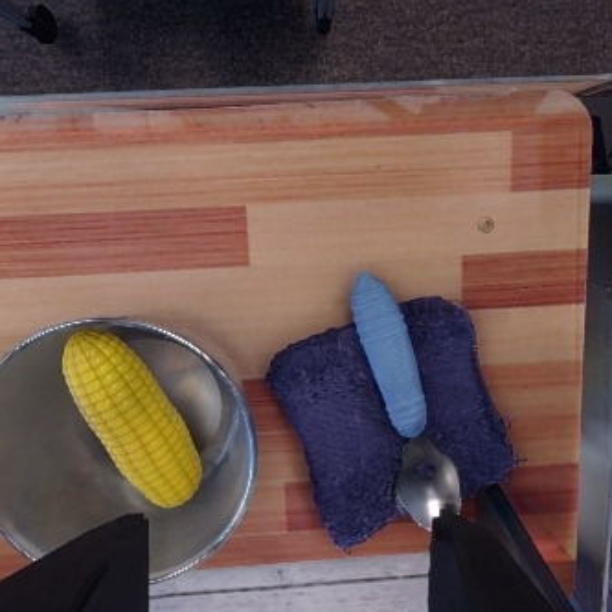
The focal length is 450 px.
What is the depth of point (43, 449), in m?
0.213
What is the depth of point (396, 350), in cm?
21.0
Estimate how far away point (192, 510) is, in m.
0.217
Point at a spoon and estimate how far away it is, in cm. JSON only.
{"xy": [375, 300], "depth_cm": 21.1}
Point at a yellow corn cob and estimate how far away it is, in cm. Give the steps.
Location: (140, 430)
Opposite edges: (76, 332), (187, 499)
Span in pixels = √((187 − 76)² + (499 − 332)²) = 201 px
Actual span ≈ 9.3 cm
Depth = focal length × actual span / span in pixels = 450 × 9.3 / 201 = 20.8 cm
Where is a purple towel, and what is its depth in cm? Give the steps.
Location: (340, 408)
Opposite edges: (307, 338), (383, 527)
Span in pixels = √((383 − 307)² + (527 − 338)²) = 204 px
Actual span ≈ 10.5 cm
Depth = focal length × actual span / span in pixels = 450 × 10.5 / 204 = 23.2 cm
